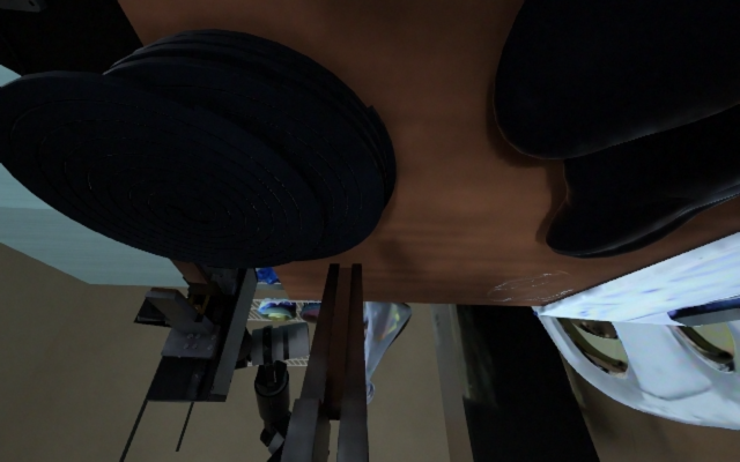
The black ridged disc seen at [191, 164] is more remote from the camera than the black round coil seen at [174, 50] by 0.022 m.
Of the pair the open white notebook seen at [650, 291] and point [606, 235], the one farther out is the open white notebook seen at [650, 291].
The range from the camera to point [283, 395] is 0.489 m.
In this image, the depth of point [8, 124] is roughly 0.079 m.
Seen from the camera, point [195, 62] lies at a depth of 0.070 m.
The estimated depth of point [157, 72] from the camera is 0.070 m.
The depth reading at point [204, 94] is 0.075 m.
